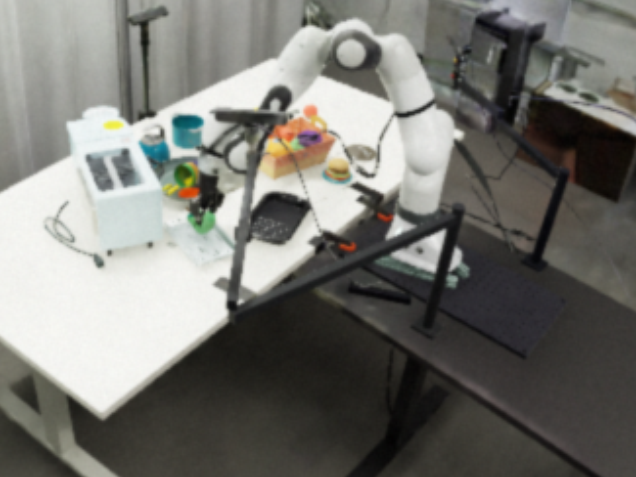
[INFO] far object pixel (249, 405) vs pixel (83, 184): pixel (249, 405)
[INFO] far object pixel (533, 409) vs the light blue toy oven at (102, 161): the light blue toy oven at (102, 161)
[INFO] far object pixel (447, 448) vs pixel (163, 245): pixel (447, 448)
